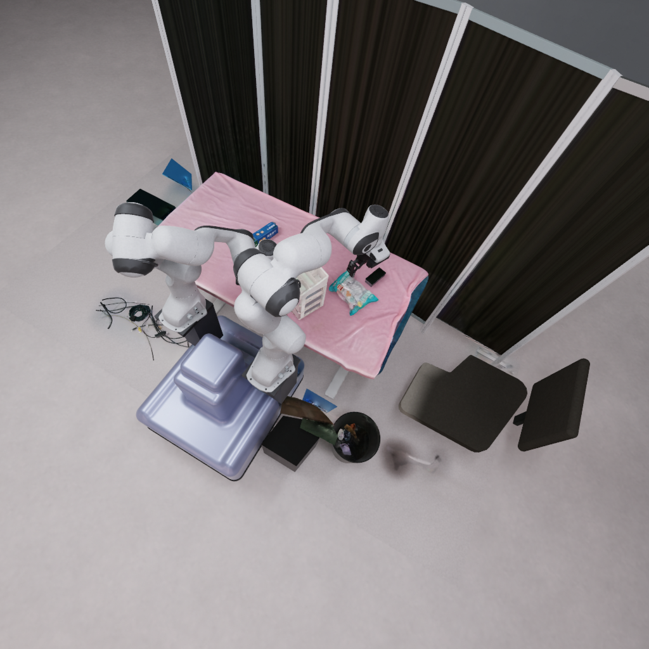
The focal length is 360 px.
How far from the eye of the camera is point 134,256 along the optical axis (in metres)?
1.027

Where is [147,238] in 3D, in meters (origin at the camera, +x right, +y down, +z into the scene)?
(-0.515, -0.250, 1.043)

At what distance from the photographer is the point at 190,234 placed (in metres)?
1.088

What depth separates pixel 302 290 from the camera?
1571mm

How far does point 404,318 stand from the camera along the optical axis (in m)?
1.787

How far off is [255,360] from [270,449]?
1.874ft

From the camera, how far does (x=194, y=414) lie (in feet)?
5.987

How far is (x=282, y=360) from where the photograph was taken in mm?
1472

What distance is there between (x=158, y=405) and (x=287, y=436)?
678 mm

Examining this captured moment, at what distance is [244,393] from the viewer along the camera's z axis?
1.870 metres

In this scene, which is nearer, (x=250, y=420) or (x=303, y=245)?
(x=303, y=245)

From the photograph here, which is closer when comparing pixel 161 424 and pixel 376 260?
pixel 376 260

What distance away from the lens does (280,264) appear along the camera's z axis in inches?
37.94

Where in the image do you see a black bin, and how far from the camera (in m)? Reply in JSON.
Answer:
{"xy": [365, 437], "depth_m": 2.054}

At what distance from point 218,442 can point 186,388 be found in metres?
0.368

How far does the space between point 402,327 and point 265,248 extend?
81.5 cm

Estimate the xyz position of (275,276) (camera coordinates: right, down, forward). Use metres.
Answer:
(-0.131, -0.129, 0.954)
